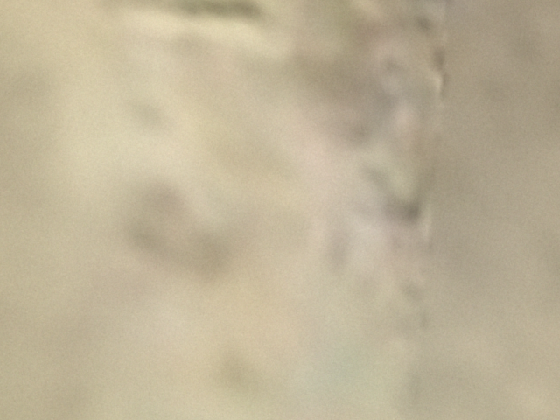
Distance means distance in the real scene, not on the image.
How distant is the spot at (176, 90) from the spot at (84, 34)? Around 0.9 in
Identify the one closer to the camera: the spot at (97, 72) or the spot at (452, 1). The spot at (97, 72)
Estimate depth: the spot at (368, 350). Around 8.1 in
how far apart the spot at (452, 1) and the spot at (97, 72) Around 3.7 in
Quick check: how far is the spot at (368, 350) from the spot at (219, 192)? Around 1.8 in
Distance of the spot at (219, 192) from the lens? Around 8.3 in
Where along the depth axis is the spot at (84, 34), counting from the camera? Around 8.5 in
